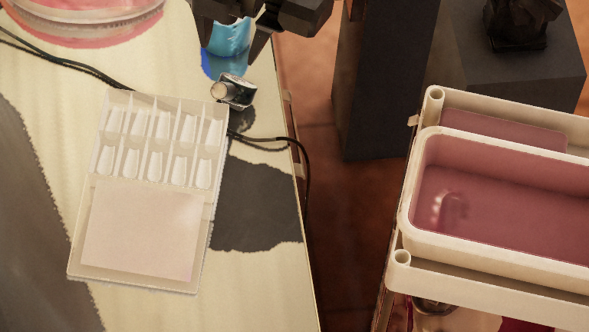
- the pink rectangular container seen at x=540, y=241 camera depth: 1.59 metres
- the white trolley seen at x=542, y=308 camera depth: 1.53 metres
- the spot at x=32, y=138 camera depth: 1.68 metres
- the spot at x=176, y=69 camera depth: 1.74 metres
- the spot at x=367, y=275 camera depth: 2.57 metres
